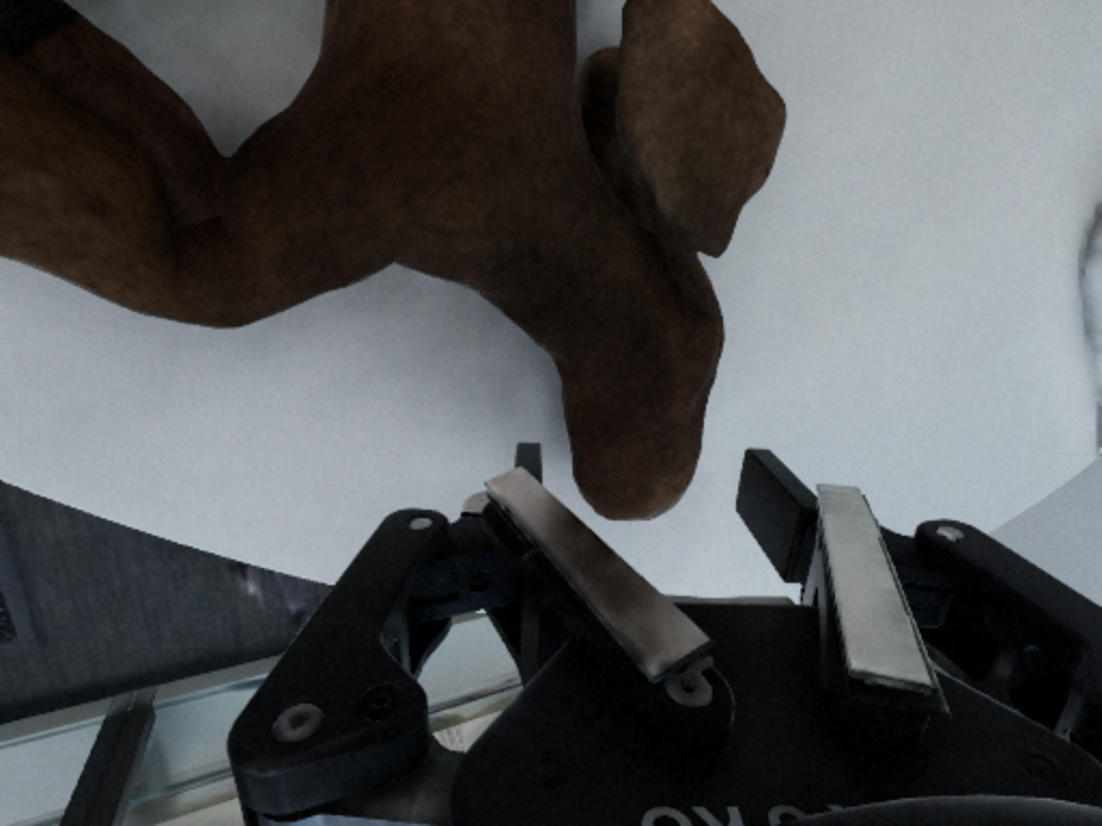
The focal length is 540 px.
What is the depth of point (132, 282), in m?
0.092
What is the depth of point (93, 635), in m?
0.852
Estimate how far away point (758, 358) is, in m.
0.207
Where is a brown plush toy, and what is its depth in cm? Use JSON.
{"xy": [554, 246], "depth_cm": 11.0}
